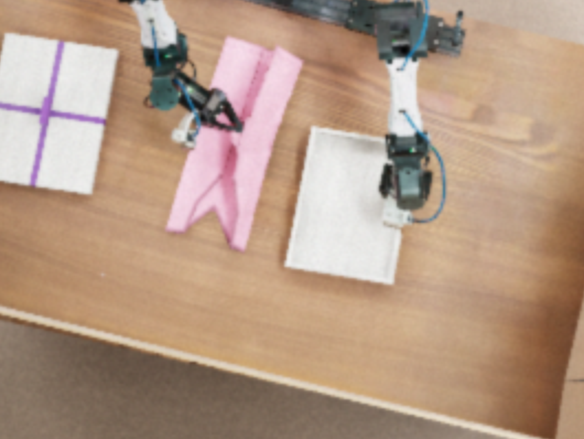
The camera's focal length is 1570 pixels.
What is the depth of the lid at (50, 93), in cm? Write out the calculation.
Real span ~ 30.6 cm
Edge pixels: (33, 187), (61, 42)
Span in pixels = sqrt((61 - 33)**2 + (187 - 42)**2) = 148 px
Depth = focal length * real span / span in pixels = 1570 * 30.6 / 148 = 324.6 cm
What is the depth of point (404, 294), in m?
3.25
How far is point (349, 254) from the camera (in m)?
3.24
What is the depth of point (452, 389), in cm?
321.9
